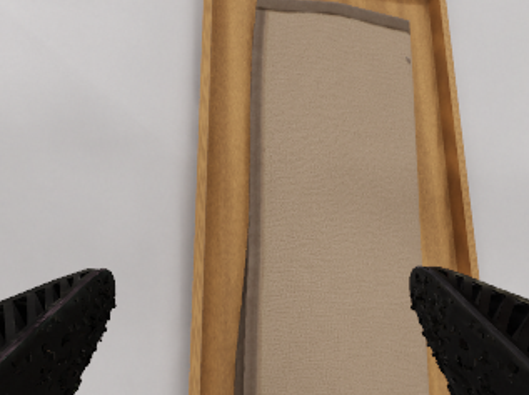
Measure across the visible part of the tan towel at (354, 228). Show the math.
True span ≈ 16.7 cm
Edges: (246, 228), (420, 228)
Span in the image = 420 - 246 = 174 px
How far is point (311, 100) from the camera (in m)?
0.302
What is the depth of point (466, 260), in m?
0.298
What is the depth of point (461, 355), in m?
0.058
